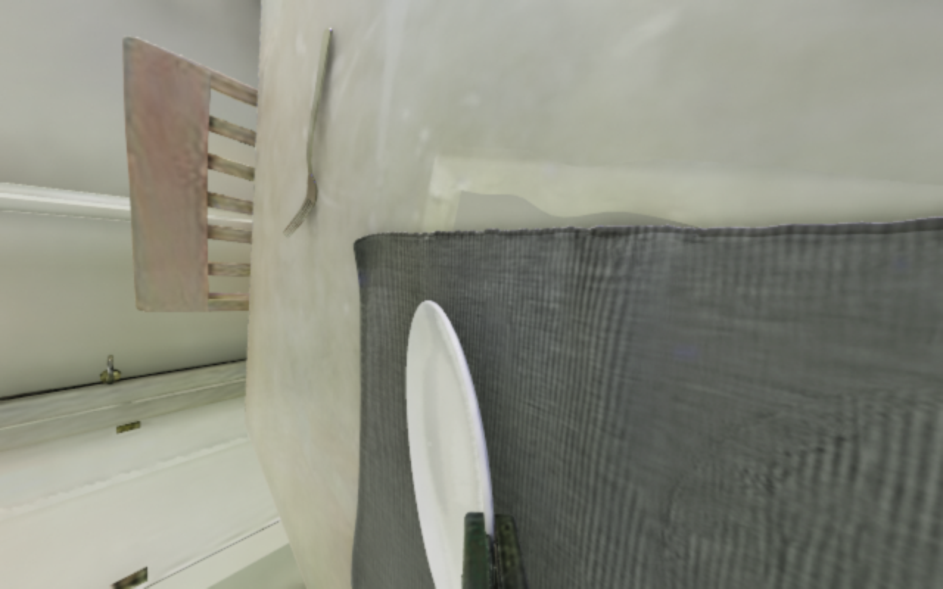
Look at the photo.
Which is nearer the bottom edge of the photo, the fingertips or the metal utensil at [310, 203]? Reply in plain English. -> The fingertips are nearer the bottom of the photo than the metal utensil at [310, 203].
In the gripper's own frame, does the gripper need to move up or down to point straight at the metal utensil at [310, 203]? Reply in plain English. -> In the tool frame, the vertical direction toward the metal utensil at [310, 203] is up.
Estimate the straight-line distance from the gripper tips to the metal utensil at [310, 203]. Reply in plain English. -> The distance from the fingertips to the metal utensil is 342 mm.
